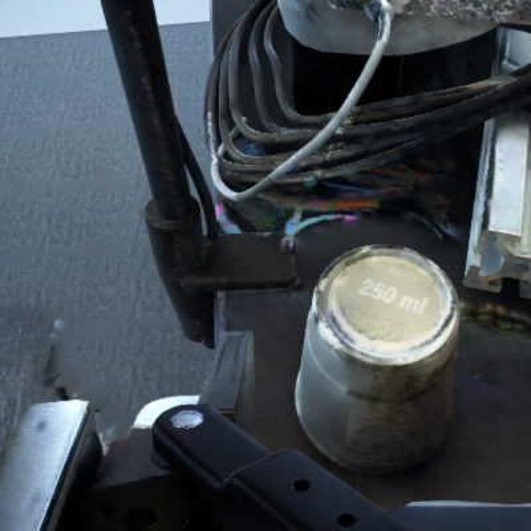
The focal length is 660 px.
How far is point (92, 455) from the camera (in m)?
0.10
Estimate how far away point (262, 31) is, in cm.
42.4
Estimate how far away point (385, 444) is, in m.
0.23
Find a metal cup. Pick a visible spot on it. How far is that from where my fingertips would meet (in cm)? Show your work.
Where the fingertips would meet: pixel (422, 342), depth ≈ 16.9 cm
Metal cup: pixel (376, 393), depth ≈ 21.1 cm
Ahead = object depth − fingertip depth = 21.1 − 16.9 = 4.2 cm
Right of the fingertips ≈ -0.8 cm
Down from the fingertips ≈ 2.1 cm
Total distance = √(ahead² + right² + down²) = √(4.2² + (-0.8)² + 2.1²) = 4.8 cm
